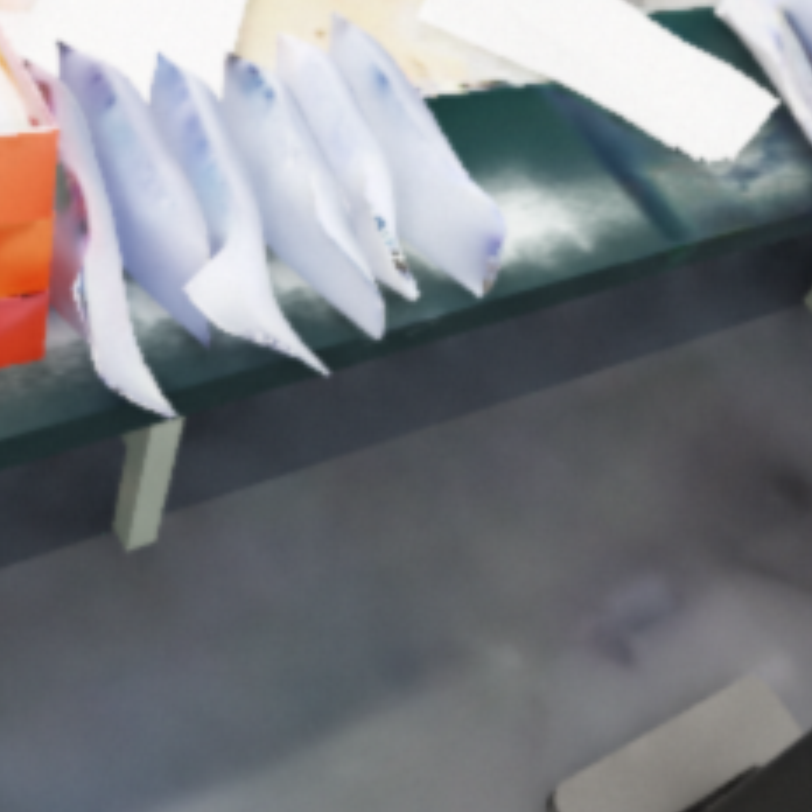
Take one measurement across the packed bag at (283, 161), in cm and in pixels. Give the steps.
Real size ≈ 18.7 cm
Edges: (247, 59), (336, 307)
Size in pixels = √((336 − 247)² + (307 − 59)²) = 263 px
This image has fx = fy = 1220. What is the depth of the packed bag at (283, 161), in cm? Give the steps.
Distance = focal length × real size ÷ size in pixels = 1220 × 18.7 ÷ 263 = 86.7 cm
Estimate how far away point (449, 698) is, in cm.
163.2
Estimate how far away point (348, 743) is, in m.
1.545
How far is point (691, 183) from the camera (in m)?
1.126
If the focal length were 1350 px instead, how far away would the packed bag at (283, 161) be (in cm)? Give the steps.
Distance = focal length × real size ÷ size in pixels = 1350 × 18.7 ÷ 263 = 96.0 cm
